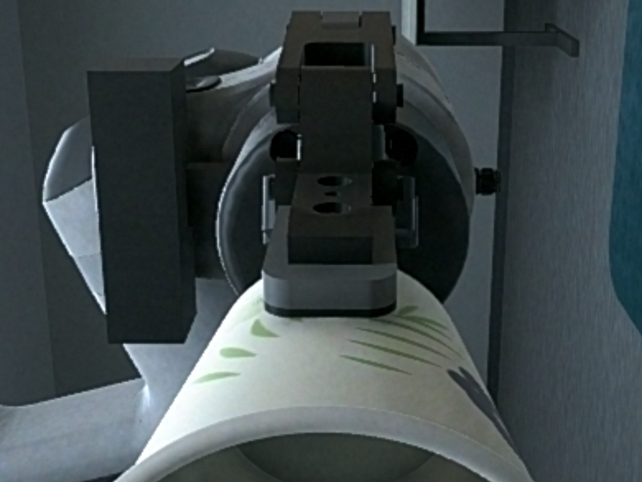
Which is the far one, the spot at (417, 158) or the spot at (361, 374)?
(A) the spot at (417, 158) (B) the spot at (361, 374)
(A) the spot at (417, 158)
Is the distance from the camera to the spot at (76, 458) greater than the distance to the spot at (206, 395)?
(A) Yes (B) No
(A) Yes
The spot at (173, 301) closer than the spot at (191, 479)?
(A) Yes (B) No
(B) No
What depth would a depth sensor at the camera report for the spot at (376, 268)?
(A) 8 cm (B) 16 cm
(B) 16 cm
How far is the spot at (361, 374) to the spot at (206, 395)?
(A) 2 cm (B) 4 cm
(A) 2 cm
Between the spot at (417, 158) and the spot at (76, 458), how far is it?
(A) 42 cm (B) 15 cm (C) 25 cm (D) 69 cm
(C) 25 cm
